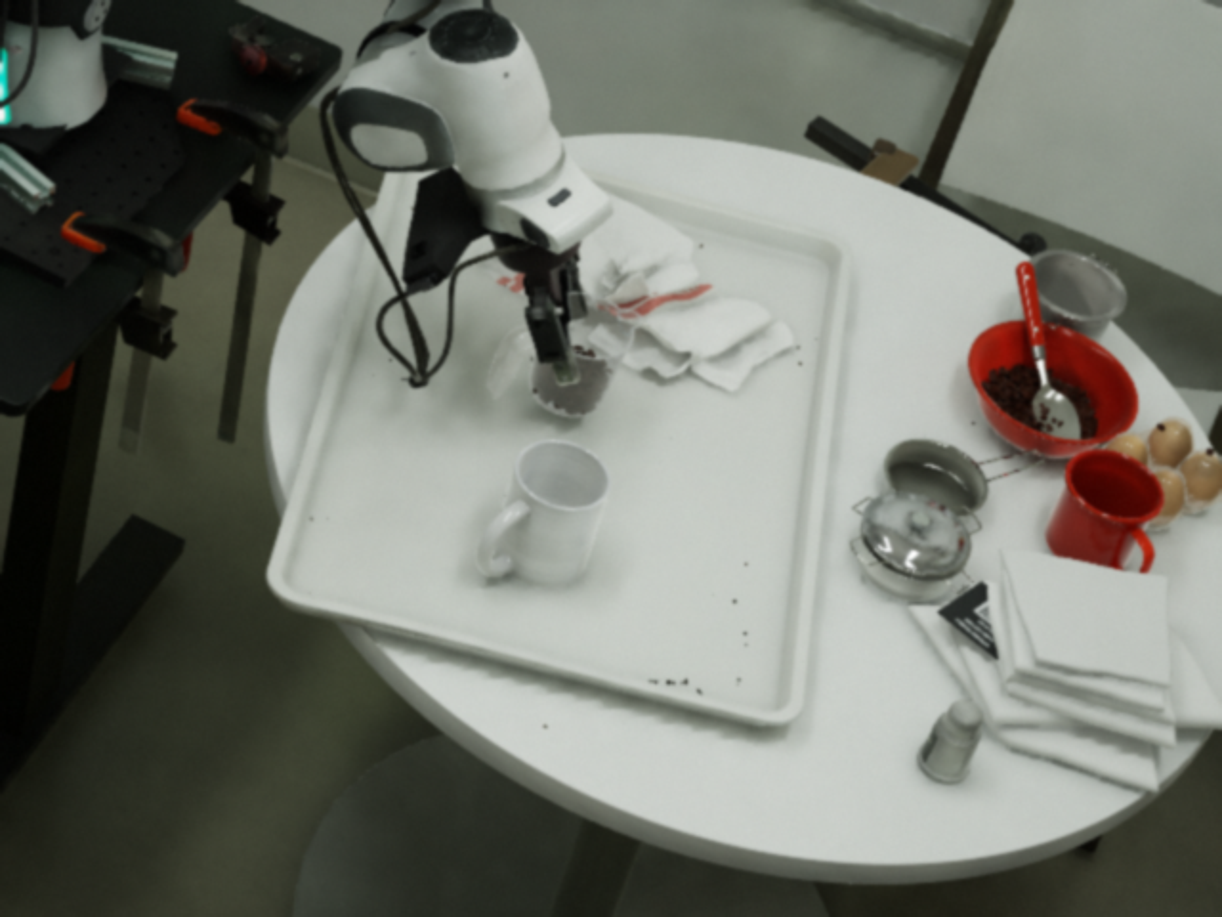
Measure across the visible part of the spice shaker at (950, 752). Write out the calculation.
Actual size ≈ 4.1 cm
Edges: (924, 741), (971, 761)
Apparent size = √((971 − 924)² + (761 − 741)²) = 51 px
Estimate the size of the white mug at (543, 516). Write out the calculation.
Actual size ≈ 12.4 cm
Edges: (522, 582), (569, 441)
Apparent size = √((569 − 522)² + (582 − 441)²) = 149 px
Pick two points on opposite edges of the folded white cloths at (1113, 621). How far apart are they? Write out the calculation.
Actual size ≈ 13.4 cm
Edges: (1016, 604), (1168, 632)
Apparent size = √((1168 − 1016)² + (632 − 604)²) = 155 px
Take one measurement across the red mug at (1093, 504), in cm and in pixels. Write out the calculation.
Actual size ≈ 8.6 cm
Edges: (1058, 497), (1153, 518)
Apparent size = √((1153 − 1058)² + (518 − 497)²) = 97 px
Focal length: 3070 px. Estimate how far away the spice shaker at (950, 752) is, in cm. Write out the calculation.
Depth = focal length × actual size / apparent size = 3070 × 4.1 / 51 = 246.8 cm
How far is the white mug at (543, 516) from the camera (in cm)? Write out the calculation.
Depth = focal length × actual size / apparent size = 3070 × 12.4 / 149 = 255.5 cm
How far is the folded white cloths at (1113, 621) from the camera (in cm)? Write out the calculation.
Depth = focal length × actual size / apparent size = 3070 × 13.4 / 155 = 265.4 cm
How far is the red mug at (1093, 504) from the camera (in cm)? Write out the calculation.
Depth = focal length × actual size / apparent size = 3070 × 8.6 / 97 = 272.2 cm
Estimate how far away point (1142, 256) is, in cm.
351.9
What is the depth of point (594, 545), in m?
2.61
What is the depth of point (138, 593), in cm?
335.1
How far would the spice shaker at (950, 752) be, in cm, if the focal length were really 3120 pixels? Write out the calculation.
Depth = focal length × actual size / apparent size = 3120 × 4.1 / 51 = 250.8 cm
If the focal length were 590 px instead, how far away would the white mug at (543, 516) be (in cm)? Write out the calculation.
Depth = focal length × actual size / apparent size = 590 × 12.4 / 149 = 49.1 cm
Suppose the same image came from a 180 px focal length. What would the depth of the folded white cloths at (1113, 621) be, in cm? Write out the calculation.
Depth = focal length × actual size / apparent size = 180 × 13.4 / 155 = 15.6 cm
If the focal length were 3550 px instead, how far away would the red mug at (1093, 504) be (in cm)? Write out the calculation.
Depth = focal length × actual size / apparent size = 3550 × 8.6 / 97 = 314.7 cm
